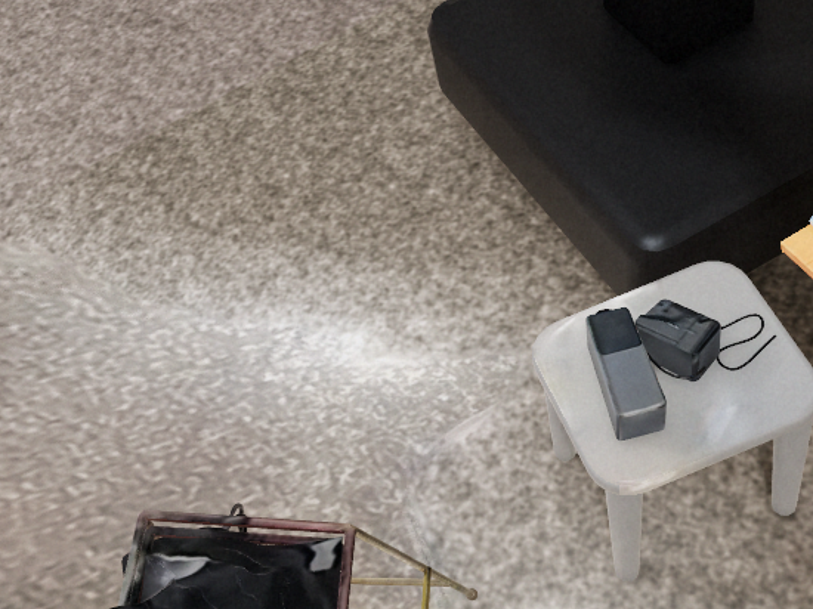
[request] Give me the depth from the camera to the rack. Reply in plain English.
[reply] The depth is 1.22 m.
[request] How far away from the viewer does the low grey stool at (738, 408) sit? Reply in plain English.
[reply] 1.23 m, roughly.
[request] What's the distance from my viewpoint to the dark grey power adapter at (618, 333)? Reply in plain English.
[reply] Roughly 1.24 m.
